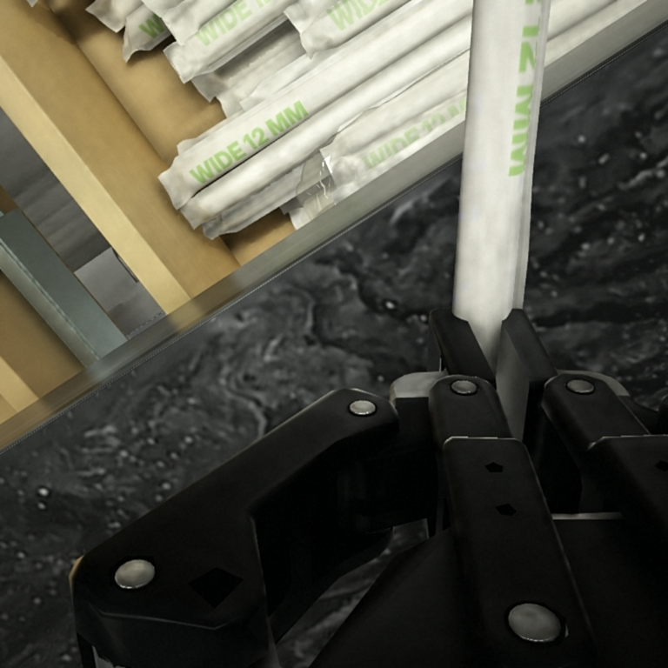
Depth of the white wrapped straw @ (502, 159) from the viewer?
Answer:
Approximately 14.3 cm.
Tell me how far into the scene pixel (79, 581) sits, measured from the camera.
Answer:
Approximately 8.4 cm.
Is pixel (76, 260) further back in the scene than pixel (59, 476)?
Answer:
Yes.
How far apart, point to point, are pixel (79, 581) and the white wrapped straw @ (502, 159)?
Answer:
Approximately 10.6 cm.
